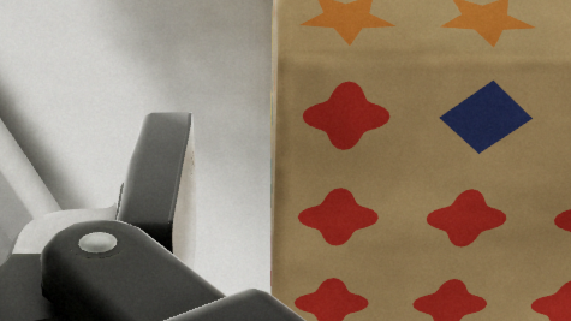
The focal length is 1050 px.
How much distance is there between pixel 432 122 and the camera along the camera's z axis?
5.72 inches

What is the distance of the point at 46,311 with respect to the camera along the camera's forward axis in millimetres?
107

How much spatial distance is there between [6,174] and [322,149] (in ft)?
0.294

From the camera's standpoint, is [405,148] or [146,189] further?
[405,148]

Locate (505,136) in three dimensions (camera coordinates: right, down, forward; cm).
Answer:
(3.1, -0.3, 14.7)

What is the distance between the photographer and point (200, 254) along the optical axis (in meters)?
0.245

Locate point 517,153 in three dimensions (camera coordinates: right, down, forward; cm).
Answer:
(3.3, -0.1, 14.9)

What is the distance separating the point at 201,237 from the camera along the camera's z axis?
0.241m

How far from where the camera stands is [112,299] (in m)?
0.100

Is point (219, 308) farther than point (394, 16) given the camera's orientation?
No

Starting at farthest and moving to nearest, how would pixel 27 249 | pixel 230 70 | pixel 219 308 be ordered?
pixel 230 70, pixel 27 249, pixel 219 308

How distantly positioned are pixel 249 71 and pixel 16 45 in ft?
0.152

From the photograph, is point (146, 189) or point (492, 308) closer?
point (146, 189)

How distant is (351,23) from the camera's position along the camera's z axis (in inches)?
5.68

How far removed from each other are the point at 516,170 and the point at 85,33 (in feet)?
0.306

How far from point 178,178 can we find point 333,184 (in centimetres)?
3.0

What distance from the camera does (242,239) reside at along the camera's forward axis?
242 millimetres

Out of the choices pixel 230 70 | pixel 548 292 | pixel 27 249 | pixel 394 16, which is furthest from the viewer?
pixel 230 70

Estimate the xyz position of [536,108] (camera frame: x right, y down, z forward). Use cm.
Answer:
(3.4, -0.7, 14.4)

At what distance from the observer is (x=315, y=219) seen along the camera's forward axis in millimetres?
157

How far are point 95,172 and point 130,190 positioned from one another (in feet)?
0.339

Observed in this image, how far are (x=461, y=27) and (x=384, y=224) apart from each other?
32 mm

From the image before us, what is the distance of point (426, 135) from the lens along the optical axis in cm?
14.7
